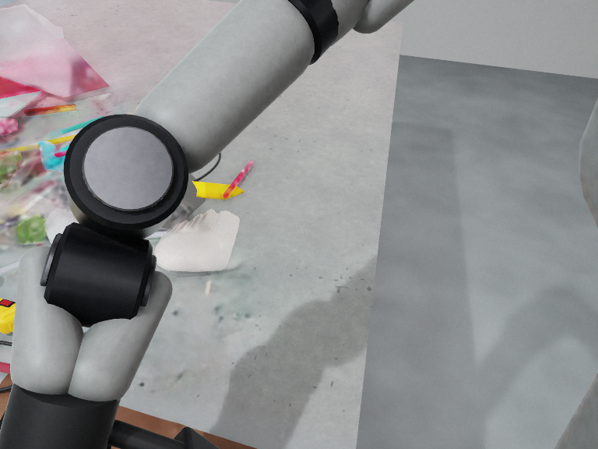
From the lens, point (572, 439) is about 0.18 metres away.
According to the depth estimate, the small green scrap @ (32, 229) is 0.67 metres from the camera.
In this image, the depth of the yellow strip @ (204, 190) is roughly 0.79 metres.
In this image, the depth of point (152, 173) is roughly 0.29 metres.
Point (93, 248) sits 0.30 metres from the camera.
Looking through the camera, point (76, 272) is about 0.29 metres away.
